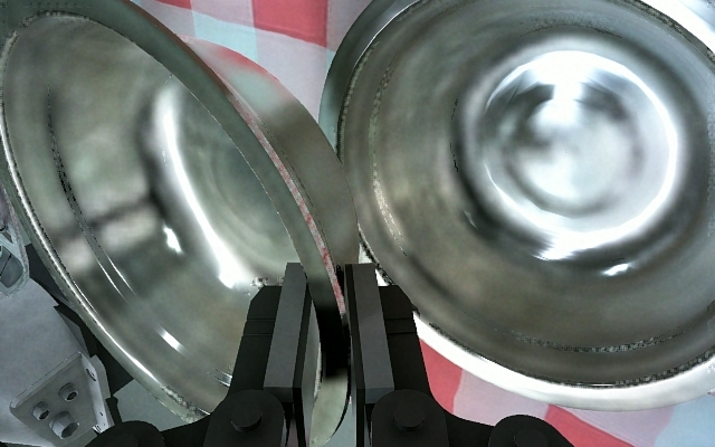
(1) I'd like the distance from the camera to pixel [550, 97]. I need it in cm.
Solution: 17.8 cm
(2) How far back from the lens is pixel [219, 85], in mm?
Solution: 99 mm
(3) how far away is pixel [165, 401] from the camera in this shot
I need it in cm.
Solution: 18.7 cm
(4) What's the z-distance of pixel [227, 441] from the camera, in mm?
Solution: 90 mm
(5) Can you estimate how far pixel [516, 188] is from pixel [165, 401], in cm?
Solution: 13.8 cm
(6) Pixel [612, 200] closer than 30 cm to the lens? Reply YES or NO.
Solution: YES
